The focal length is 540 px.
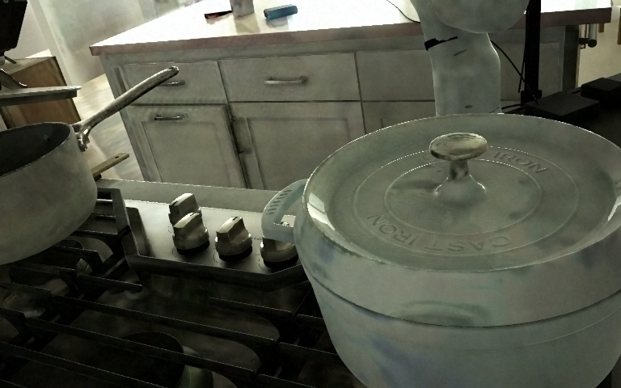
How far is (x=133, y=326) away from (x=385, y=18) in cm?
130.9

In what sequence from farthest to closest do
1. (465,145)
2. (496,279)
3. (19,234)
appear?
1. (19,234)
2. (465,145)
3. (496,279)

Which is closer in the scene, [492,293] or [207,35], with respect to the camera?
[492,293]

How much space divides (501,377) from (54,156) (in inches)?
20.85

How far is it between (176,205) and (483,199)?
17.10 inches

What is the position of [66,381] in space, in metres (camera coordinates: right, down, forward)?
(-0.245, 0.188, 0.545)

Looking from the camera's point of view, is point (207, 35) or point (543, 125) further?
point (207, 35)

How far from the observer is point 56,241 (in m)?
0.642

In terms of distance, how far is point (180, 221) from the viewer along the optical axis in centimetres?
64.7

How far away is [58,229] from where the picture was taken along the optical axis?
0.634 m

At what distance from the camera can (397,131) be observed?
465 millimetres

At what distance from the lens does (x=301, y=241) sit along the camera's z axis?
0.367 metres

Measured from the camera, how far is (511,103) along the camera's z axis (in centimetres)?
157.8

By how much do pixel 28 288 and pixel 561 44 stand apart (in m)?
1.410

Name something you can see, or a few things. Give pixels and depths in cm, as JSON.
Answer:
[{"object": "dutch oven lid", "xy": [429, 201], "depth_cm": 38.0}, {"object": "hob grate", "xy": [206, 273], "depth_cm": 55.9}, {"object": "saucepan", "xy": [30, 204], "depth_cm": 60.3}]

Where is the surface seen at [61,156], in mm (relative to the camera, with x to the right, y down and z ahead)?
(-290, -44, 631)

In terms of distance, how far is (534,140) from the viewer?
1.397ft

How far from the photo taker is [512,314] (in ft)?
0.920
